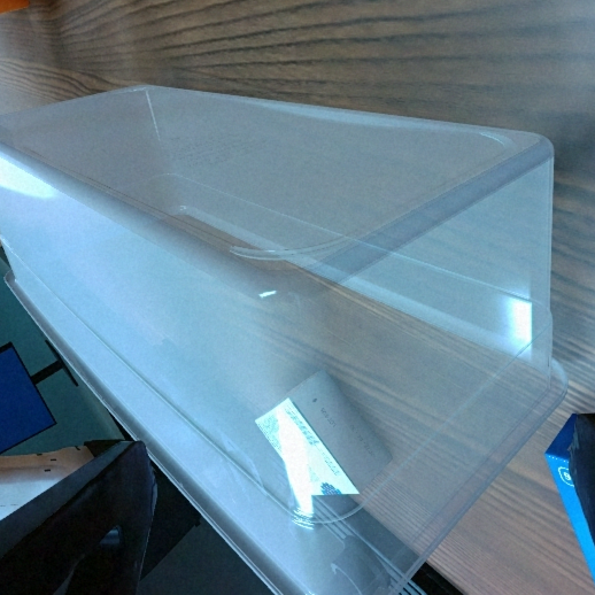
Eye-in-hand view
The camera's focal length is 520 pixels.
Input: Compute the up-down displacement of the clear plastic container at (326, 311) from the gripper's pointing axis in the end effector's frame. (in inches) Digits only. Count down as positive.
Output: -0.9
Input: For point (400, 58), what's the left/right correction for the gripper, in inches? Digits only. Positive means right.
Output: +0.8
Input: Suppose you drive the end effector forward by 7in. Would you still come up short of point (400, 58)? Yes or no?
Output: no
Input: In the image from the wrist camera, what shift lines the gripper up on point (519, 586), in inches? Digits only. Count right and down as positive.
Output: (+4.5, +9.7)
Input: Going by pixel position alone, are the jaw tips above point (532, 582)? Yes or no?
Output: yes
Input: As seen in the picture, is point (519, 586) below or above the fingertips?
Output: below
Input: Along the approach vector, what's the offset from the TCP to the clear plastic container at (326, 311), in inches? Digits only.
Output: 0.6
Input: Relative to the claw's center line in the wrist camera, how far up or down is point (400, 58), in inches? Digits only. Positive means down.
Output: -2.7
